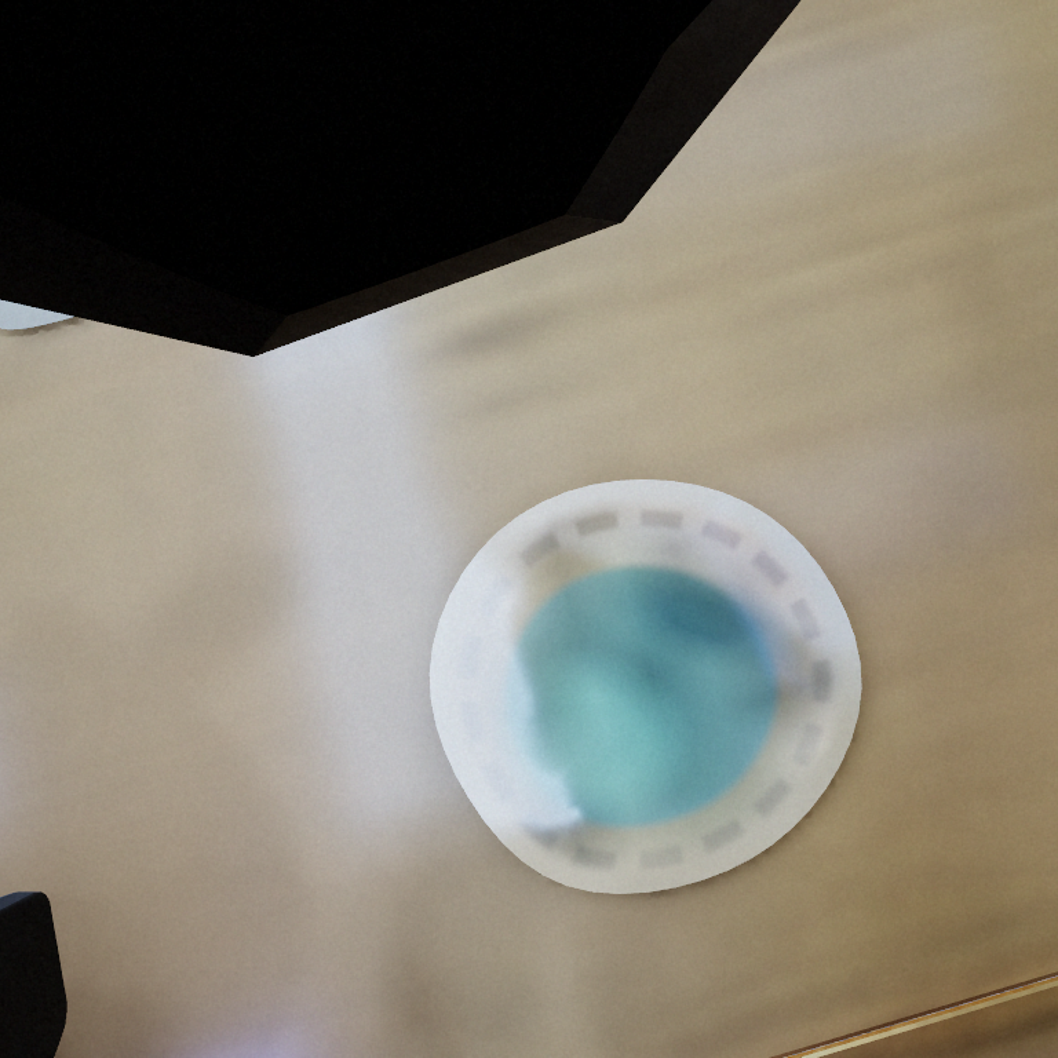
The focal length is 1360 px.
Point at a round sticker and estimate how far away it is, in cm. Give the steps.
Position in the image: (626, 652)
Edge pixels: (456, 775), (833, 586)
Size in pixels = sqrt((833 - 456)^2 + (775 - 586)^2) = 422 px
Real size: about 6.3 cm
Distance from the camera = focal length * real size / size in pixels = 1360 * 6.3 / 422 = 20.3 cm
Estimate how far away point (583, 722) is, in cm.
20.3
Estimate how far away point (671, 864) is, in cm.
20.0
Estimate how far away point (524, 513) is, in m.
0.21
